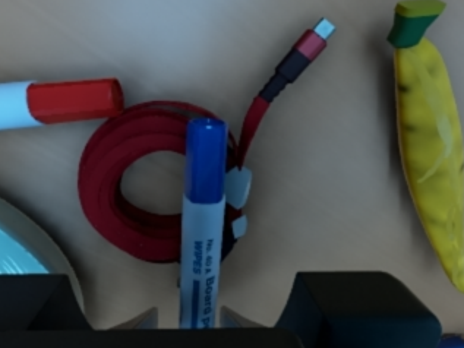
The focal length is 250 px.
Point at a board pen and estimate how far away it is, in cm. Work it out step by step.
Location: (204, 256)
Edges: (181, 261), (219, 262)
Apparent size = sqrt((219 - 181)^2 + (262 - 261)^2) = 38 px
Actual size: about 1.7 cm
Distance from the camera = focal length * actual size / apparent size = 250 * 1.7 / 38 = 11.2 cm
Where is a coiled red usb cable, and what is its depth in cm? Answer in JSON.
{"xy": [107, 157], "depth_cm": 10.9}
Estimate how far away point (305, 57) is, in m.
0.10
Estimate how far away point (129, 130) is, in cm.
10.6
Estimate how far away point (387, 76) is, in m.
0.11
